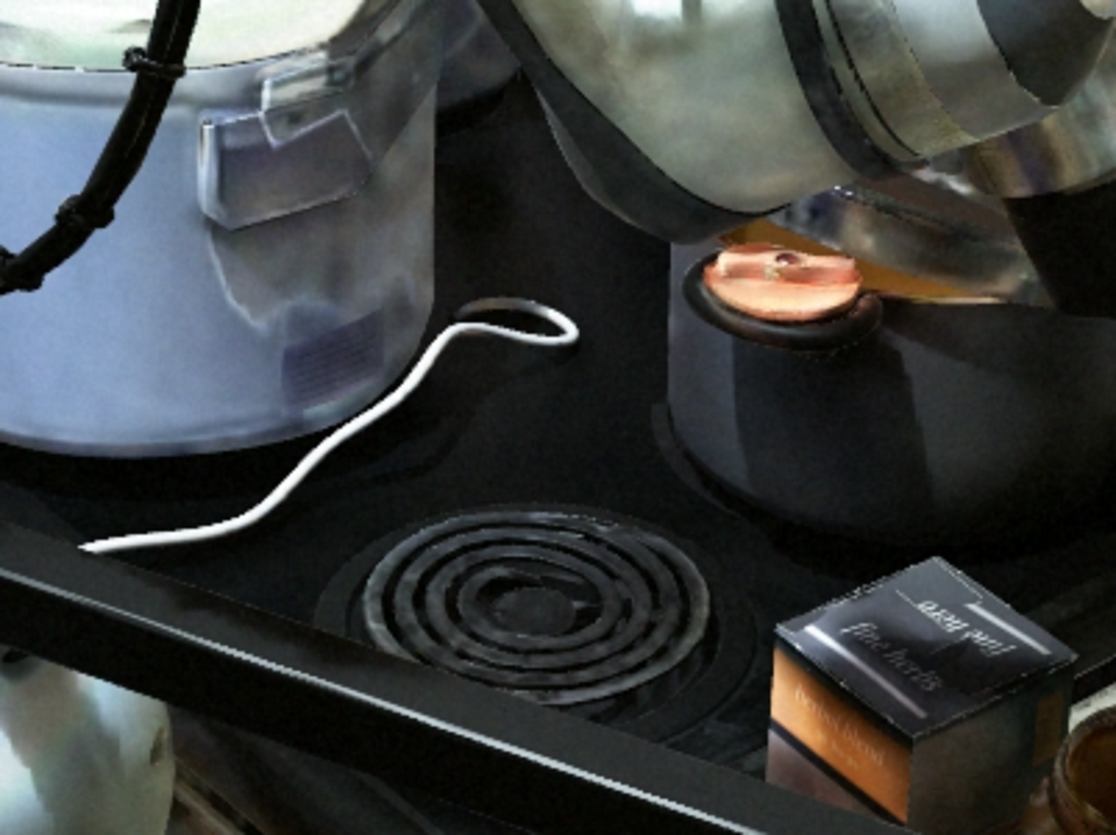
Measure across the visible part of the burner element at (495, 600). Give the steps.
Physical span ≈ 14.8 cm
Endpoints: (367, 580), (703, 634)
Span in the image = sqrt((703 - 367)^2 + (634 - 580)^2) = 340 px
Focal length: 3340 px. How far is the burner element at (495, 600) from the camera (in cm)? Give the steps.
Distance from the camera = focal length * physical span / span in the image = 3340 * 14.8 / 340 = 145.4 cm
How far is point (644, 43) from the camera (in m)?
1.018
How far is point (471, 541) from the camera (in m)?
1.476
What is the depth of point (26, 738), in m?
0.771
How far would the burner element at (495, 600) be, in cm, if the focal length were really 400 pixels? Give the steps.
Distance from the camera = focal length * physical span / span in the image = 400 * 14.8 / 340 = 17.4 cm
